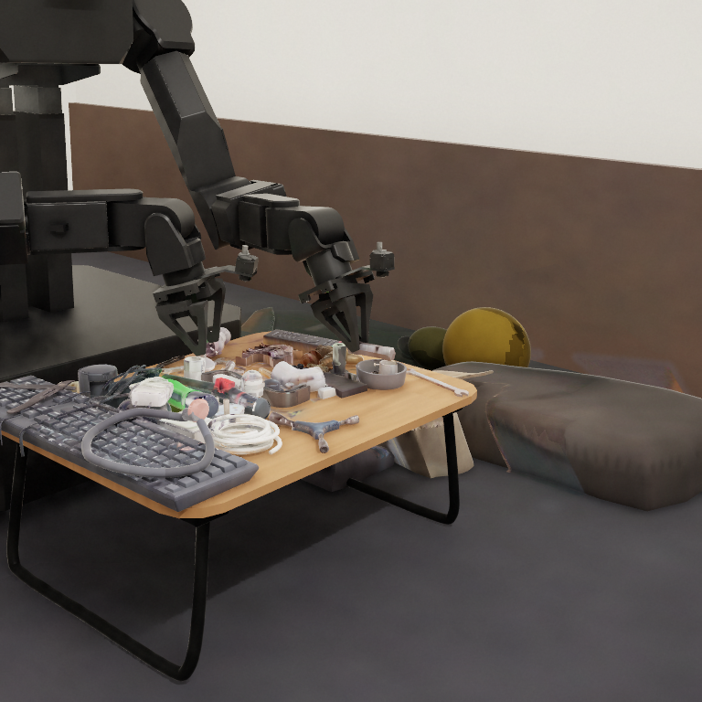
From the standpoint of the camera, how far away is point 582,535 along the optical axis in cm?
152.3

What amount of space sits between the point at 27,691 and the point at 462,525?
2.311 ft

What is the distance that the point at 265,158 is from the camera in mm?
2832

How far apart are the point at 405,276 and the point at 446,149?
0.359 m

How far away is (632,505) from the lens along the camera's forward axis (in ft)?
5.314

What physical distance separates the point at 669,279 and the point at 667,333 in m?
0.121

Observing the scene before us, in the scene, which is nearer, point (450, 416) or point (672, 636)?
point (672, 636)

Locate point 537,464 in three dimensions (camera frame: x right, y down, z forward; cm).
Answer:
(33.1, 20.2, 171.7)

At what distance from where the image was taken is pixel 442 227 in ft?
8.119

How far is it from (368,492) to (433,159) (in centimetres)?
111.0

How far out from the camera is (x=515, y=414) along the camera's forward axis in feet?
5.718

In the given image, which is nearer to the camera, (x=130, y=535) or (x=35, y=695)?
(x=35, y=695)

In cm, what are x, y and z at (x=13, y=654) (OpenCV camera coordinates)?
(-41.0, 36.9, 117.7)

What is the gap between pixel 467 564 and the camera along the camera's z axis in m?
1.423

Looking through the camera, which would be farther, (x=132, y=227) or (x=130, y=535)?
(x=130, y=535)

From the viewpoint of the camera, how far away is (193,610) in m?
1.106

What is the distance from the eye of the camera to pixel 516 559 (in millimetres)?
1441
